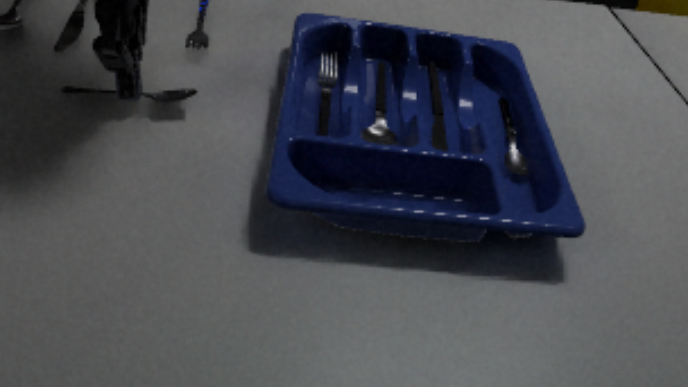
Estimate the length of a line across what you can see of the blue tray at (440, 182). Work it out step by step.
Physical size: about 28.2 cm
Opposite edges: (278, 113), (558, 153)
Size in pixels = sqrt((558 - 278)^2 + (153 - 113)^2) = 283 px
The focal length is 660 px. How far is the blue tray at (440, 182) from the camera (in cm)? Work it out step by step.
Distance from the camera = focal length * physical size / size in pixels = 660 * 28.2 / 283 = 65.8 cm
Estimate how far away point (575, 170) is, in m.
0.731
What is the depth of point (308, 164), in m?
0.624
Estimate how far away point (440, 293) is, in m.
0.557
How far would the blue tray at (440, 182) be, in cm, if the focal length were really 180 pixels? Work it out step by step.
Distance from the camera = focal length * physical size / size in pixels = 180 * 28.2 / 283 = 17.9 cm
